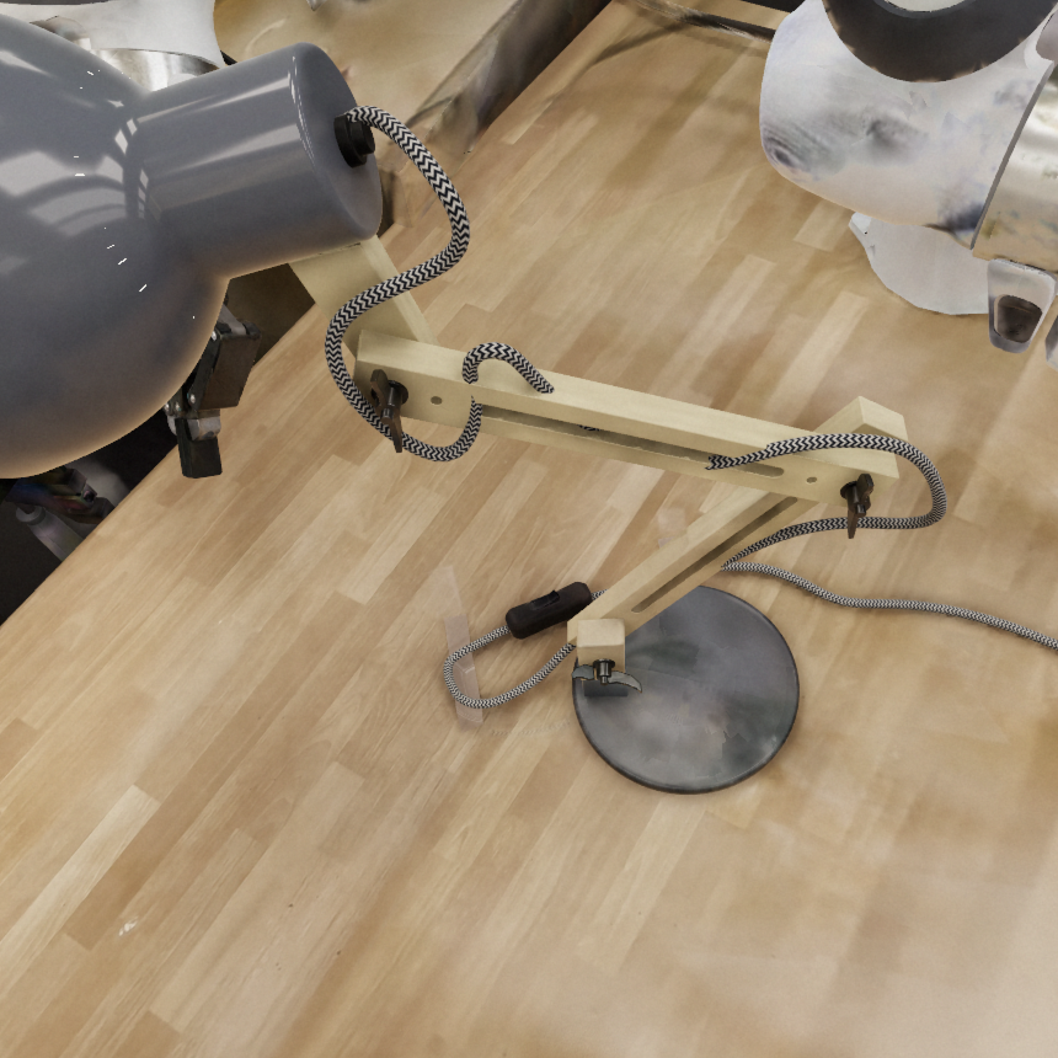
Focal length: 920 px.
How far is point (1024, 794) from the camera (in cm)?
56.8
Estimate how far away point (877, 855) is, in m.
0.557
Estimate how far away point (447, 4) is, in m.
0.909
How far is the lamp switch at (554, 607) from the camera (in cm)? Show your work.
True size ≈ 6.1 cm
Edge pixels: (508, 627), (590, 592)
Apparent size = √((590 − 508)² + (627 − 592)²) = 89 px
Depth = focal length × true size / apparent size = 920 × 6.1 / 89 = 63.1 cm
